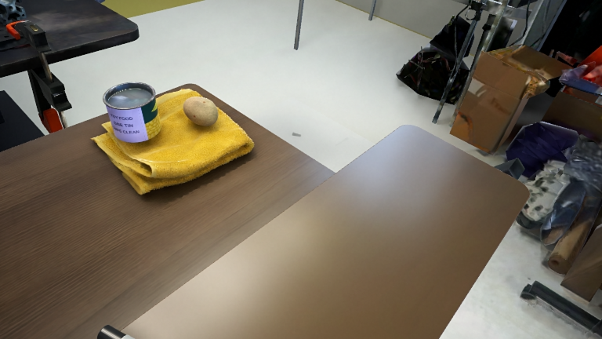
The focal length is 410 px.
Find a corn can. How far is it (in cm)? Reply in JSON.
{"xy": [121, 99], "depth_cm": 55.3}
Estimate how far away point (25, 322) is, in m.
0.375
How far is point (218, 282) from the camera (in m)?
0.284
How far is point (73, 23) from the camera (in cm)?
69.6
